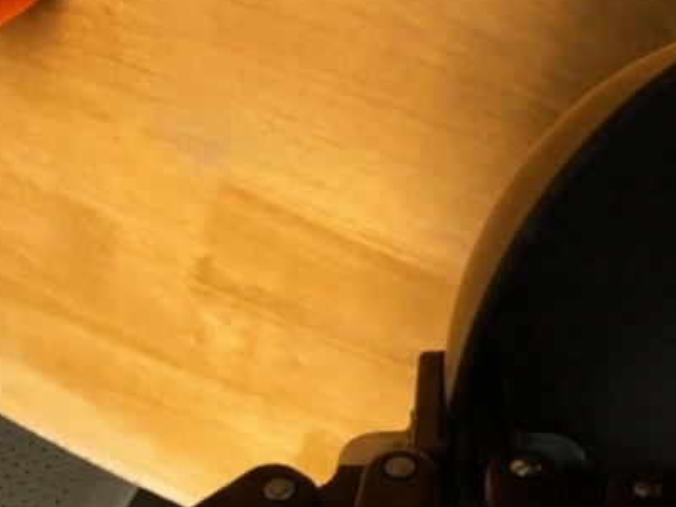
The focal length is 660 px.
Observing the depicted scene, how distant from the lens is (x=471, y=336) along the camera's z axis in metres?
0.105

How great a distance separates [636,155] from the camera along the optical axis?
158 mm

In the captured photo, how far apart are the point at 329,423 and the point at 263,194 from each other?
0.455 feet

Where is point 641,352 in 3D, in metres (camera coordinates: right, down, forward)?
(0.091, 0.029, 0.181)

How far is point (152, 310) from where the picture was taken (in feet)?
1.164

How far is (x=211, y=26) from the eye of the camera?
26.3 centimetres

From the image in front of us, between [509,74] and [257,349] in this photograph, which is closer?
[509,74]

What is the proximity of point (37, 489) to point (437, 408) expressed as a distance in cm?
102.3

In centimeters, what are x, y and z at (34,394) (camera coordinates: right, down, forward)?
(-22.0, 9.4, 43.4)

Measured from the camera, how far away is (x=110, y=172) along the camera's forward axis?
316 millimetres

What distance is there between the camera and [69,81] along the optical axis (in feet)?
0.973

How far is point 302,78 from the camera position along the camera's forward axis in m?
0.264

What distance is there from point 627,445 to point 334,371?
17.6 cm

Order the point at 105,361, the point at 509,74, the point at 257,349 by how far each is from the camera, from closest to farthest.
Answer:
1. the point at 509,74
2. the point at 257,349
3. the point at 105,361

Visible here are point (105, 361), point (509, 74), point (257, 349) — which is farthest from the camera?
point (105, 361)

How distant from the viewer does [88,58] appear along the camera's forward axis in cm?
28.7

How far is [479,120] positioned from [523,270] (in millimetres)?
104

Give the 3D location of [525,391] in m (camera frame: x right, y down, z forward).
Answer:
(0.052, 0.038, 0.176)

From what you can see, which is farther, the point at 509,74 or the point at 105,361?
the point at 105,361

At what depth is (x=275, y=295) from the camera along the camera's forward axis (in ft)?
1.063

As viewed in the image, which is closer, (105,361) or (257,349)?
(257,349)

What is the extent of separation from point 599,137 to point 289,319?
249mm

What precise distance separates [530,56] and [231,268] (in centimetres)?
17.2
